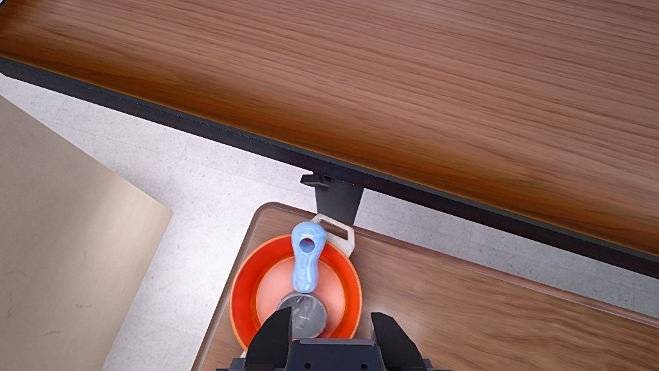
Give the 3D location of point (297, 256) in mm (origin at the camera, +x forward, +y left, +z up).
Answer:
(218, 20, -45)

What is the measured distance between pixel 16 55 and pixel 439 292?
0.325 meters

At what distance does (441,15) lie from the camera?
8.92 inches

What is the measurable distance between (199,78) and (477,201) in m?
0.176

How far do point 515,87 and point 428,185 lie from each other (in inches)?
3.36

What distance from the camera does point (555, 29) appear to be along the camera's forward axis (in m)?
0.223

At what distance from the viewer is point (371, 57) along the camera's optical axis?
215 mm

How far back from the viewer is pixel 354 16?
0.741 feet

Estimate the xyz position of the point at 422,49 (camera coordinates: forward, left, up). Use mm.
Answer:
(217, -59, 86)

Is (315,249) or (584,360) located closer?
(315,249)

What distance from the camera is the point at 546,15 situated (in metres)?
0.227

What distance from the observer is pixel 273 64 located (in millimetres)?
213

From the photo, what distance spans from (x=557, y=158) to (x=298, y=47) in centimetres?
16.6

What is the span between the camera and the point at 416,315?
0.254 meters

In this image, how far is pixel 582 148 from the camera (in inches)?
7.65

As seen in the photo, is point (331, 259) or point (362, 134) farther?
point (331, 259)

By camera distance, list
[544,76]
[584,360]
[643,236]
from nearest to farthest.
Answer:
[643,236]
[544,76]
[584,360]
